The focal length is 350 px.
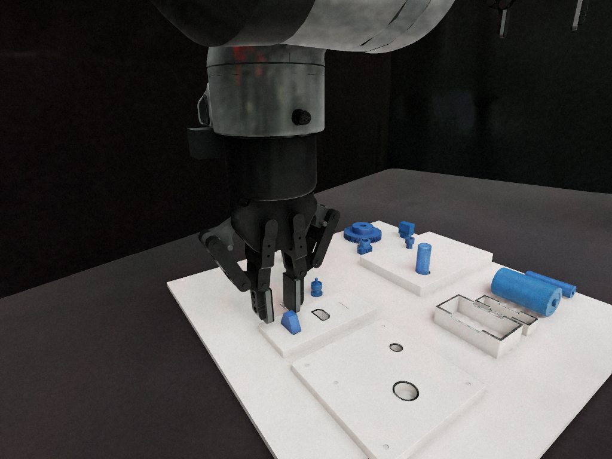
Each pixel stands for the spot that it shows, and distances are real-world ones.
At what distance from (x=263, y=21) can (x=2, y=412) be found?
347mm

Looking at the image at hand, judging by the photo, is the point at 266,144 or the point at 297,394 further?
the point at 297,394

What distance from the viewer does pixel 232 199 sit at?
281 millimetres

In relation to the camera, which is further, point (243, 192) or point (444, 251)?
point (444, 251)

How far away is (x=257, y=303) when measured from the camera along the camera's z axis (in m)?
0.318

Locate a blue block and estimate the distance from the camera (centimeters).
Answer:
[291,318], 33.3 centimeters

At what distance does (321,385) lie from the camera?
274 mm

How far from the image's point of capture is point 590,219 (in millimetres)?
649

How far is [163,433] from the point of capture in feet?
0.833

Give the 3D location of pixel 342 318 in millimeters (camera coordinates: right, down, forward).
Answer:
(37, 90, 355)

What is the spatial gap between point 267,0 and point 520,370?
328 millimetres

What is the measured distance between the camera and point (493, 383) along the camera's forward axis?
0.281 meters

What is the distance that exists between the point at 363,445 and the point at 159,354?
20.7 centimetres

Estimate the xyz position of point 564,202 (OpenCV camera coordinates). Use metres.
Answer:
(0.553, -0.057, 0.745)

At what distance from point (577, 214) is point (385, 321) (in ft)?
1.850

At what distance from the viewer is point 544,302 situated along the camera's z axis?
1.153 ft

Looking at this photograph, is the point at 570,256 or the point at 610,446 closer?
the point at 610,446

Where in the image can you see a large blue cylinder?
(534, 300)

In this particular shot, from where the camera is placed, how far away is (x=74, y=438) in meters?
0.252
